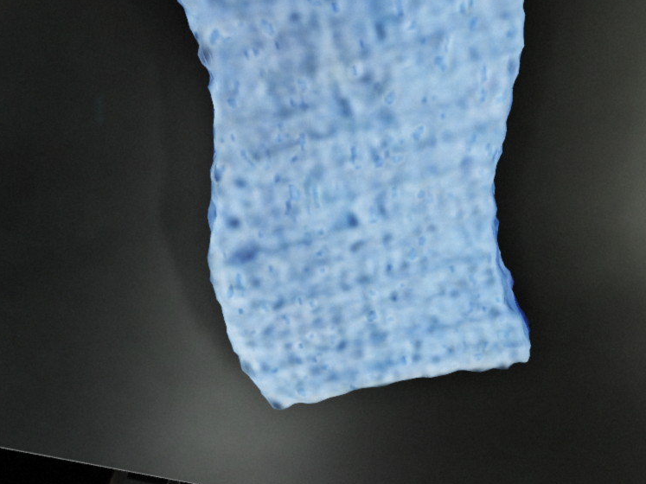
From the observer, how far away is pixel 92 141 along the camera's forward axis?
0.155 m

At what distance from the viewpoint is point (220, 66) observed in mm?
129

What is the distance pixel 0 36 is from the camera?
14.6 cm

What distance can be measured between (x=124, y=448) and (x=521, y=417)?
0.335 ft

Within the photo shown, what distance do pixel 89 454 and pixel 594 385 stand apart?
0.425 feet

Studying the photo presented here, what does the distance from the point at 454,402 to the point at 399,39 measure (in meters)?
0.095

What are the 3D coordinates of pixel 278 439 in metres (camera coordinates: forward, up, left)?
(0.186, -0.051, 0.011)

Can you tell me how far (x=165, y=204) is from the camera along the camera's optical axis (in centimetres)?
16.0

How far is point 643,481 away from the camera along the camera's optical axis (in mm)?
190

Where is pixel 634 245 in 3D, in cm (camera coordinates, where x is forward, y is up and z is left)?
(16.4, -0.1, -7.0)

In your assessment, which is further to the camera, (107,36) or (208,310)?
(208,310)

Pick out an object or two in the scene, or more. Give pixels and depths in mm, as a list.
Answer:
- blue sponge (353, 141): 136 mm

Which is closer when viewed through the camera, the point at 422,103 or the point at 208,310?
the point at 422,103

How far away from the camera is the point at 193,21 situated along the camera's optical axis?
0.416ft

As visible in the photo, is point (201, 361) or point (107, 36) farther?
point (201, 361)

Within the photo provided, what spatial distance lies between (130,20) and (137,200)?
0.039 m

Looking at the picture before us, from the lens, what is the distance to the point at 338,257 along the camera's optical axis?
0.145 m

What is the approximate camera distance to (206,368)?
6.98 inches
